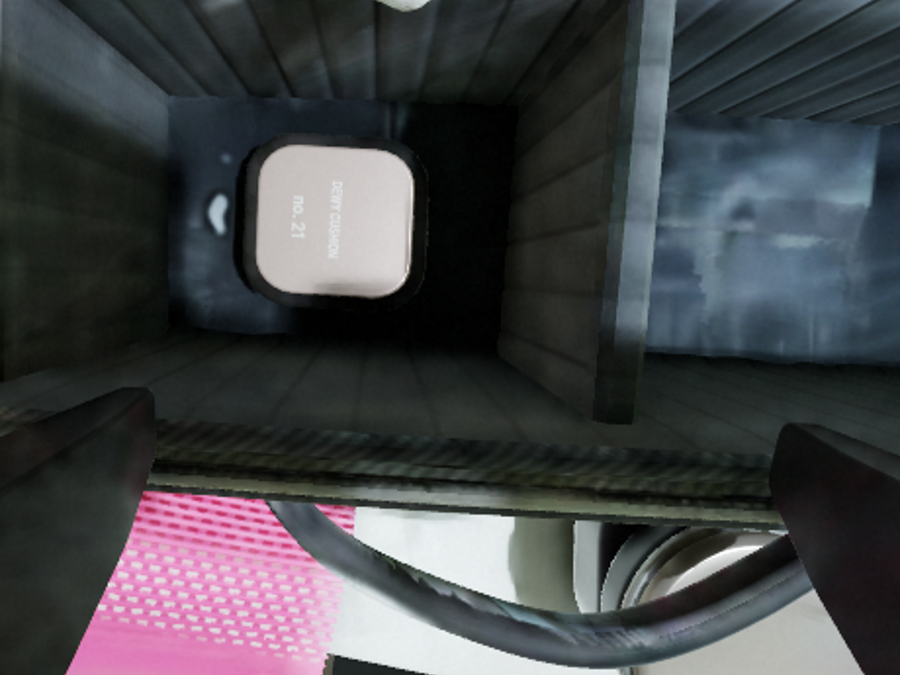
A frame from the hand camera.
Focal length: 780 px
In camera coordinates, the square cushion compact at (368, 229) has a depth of 262 millimetres.
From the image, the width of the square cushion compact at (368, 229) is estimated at 63 millimetres.
